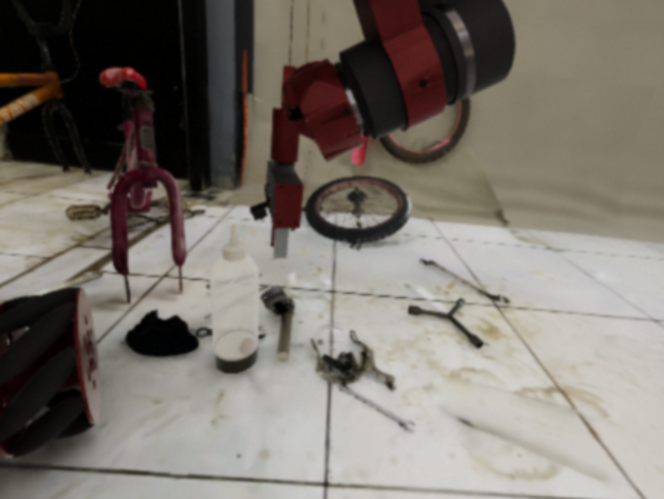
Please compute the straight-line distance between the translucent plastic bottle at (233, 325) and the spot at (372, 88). 42.0 centimetres
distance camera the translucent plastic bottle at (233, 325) 50.7 centimetres
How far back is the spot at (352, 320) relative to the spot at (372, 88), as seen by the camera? 51.1 centimetres
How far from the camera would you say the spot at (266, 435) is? 47.1 centimetres
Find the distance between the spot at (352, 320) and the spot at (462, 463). 30.7 centimetres
